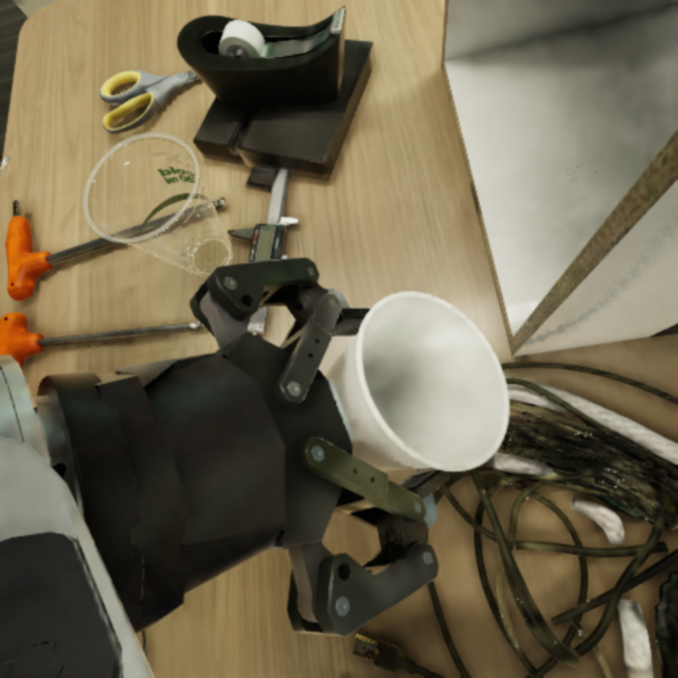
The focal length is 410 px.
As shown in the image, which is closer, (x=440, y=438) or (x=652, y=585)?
(x=440, y=438)

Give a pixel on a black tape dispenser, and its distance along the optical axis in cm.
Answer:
(266,50), 38.4 cm

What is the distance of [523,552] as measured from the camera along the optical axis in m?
0.294

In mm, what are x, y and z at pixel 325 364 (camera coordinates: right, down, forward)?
(-12, 22, 360)

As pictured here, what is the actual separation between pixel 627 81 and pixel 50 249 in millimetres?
593

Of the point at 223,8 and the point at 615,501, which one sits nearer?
the point at 615,501

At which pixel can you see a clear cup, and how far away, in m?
(155,219), 0.372 m

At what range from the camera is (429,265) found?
14.52 inches

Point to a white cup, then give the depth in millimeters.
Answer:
(448, 393), 243 millimeters

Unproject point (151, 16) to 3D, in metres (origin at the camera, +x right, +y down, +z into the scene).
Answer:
(-0.242, -0.416, 0.534)

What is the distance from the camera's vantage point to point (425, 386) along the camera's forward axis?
256mm

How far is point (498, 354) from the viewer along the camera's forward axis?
336 millimetres

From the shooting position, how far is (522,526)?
0.299m

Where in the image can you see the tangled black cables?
(658, 494)

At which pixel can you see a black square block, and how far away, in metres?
(310, 150), 0.394 metres

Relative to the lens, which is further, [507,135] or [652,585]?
[507,135]

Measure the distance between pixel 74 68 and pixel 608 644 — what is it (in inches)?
31.40

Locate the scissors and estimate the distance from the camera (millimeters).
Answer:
(146, 90), 480 millimeters

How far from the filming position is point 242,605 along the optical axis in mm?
317

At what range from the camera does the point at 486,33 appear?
0.387 m

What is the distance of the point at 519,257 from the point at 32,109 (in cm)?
61.0

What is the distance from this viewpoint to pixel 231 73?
0.380m

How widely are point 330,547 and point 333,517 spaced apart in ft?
0.072
